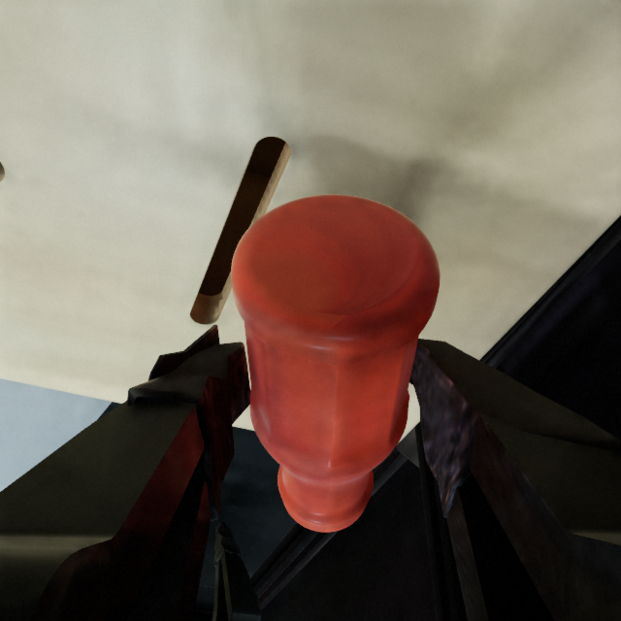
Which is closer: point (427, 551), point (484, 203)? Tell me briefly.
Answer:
Comparing point (427, 551) and point (484, 203), the smaller distance from the camera belongs to point (484, 203).
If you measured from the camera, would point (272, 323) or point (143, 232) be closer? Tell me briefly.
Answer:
Of point (272, 323) and point (143, 232), the camera is closer to point (272, 323).
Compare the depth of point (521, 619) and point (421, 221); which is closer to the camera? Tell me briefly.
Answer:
Between point (521, 619) and point (421, 221), the one closer to the camera is point (521, 619).
